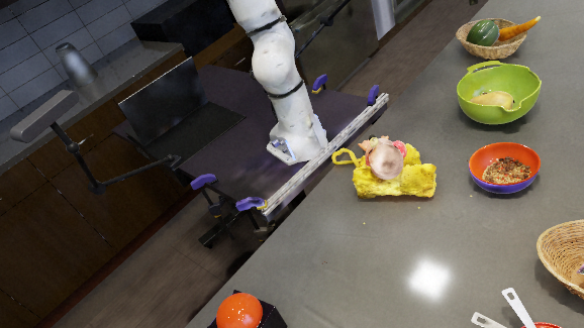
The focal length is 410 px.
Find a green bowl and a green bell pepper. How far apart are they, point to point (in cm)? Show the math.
Green bowl: pixel (523, 87), depth ≈ 104.1 cm
Green bell pepper: pixel (480, 32), depth ≈ 122.7 cm
Gap across the image ≈ 21.6 cm
Depth gap = 122.7 − 104.1 = 18.6 cm
Straight-line distance = √(gap across the image² + depth gap²) = √(21.6² + 18.6²) = 28.5 cm
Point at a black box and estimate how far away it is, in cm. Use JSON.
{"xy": [238, 324], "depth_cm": 72.0}
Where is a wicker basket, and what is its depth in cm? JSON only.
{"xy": [580, 286], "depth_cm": 68.5}
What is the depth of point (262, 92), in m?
1.72
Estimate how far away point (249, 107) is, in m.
1.66
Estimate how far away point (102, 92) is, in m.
2.14
